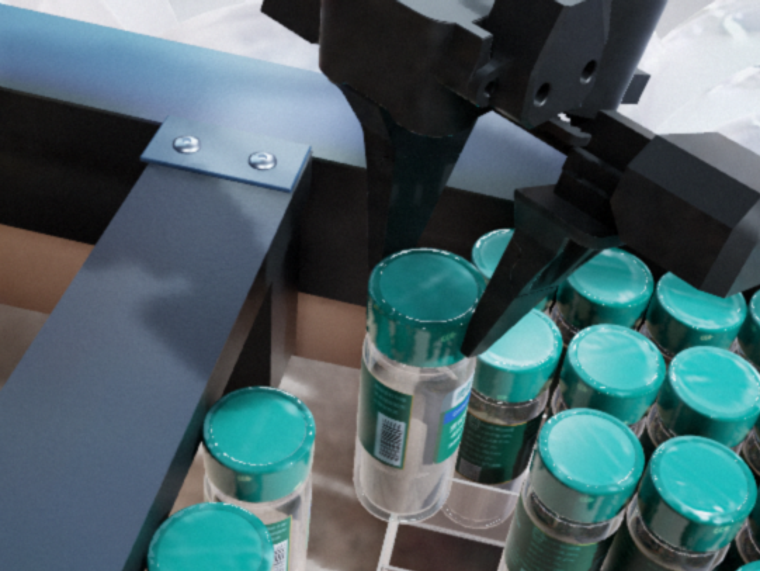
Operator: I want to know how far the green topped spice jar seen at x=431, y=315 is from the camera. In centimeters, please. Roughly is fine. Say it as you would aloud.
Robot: thirty-three centimetres
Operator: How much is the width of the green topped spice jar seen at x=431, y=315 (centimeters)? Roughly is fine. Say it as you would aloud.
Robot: four centimetres
